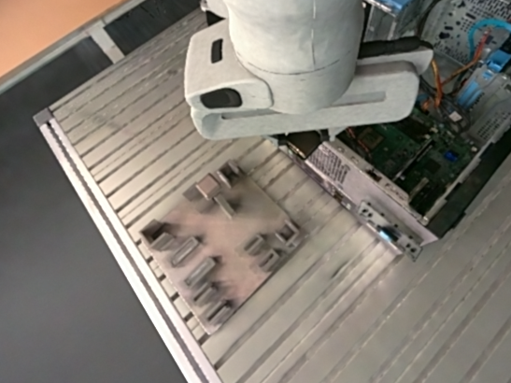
i wonder if the parts holder tray is wider than 34 cm
Return JSON. -> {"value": false}
